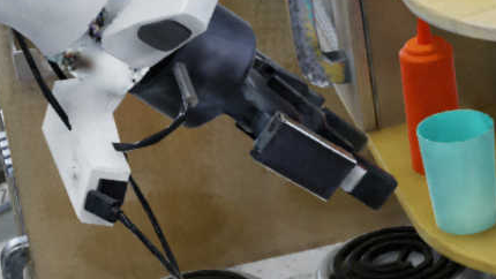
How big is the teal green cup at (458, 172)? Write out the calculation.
Actual size ≈ 7.9 cm
Edge pixels: (453, 110), (464, 234)
Size in pixels = √((464 - 453)² + (234 - 110)²) = 124 px
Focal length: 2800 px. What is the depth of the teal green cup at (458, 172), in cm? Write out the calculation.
Depth = focal length × actual size / size in pixels = 2800 × 7.9 / 124 = 178.4 cm
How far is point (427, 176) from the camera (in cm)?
173.7
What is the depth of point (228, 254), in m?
2.268
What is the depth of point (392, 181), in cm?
169.2
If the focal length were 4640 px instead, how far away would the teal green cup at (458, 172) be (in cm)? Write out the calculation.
Depth = focal length × actual size / size in pixels = 4640 × 7.9 / 124 = 295.6 cm
